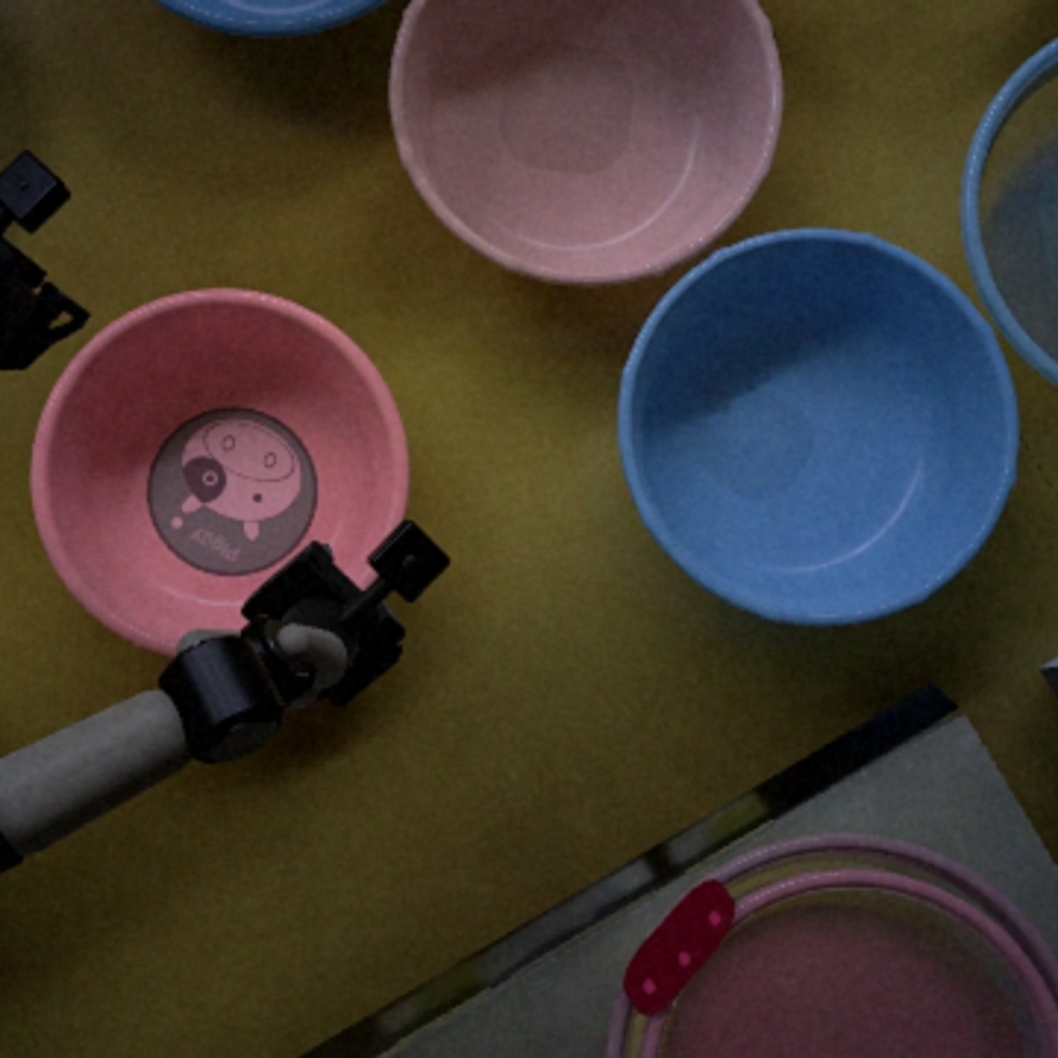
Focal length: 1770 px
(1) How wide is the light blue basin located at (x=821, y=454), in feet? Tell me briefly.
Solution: I'd put it at 1.1 ft.
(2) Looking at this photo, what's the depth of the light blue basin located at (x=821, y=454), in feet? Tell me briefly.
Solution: Its depth is about 5.4 ft.
